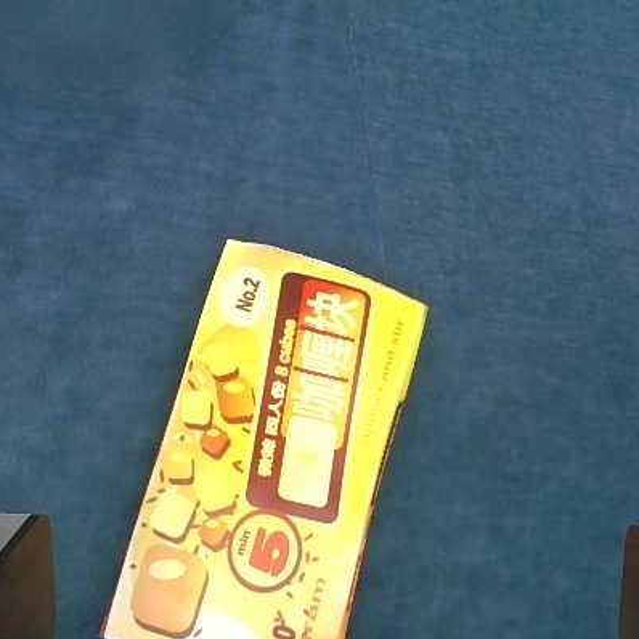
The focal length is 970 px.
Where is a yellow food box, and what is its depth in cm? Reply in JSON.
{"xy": [302, 445], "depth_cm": 34.4}
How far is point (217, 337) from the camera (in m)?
0.352
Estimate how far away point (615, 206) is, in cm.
42.9
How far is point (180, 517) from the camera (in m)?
0.327
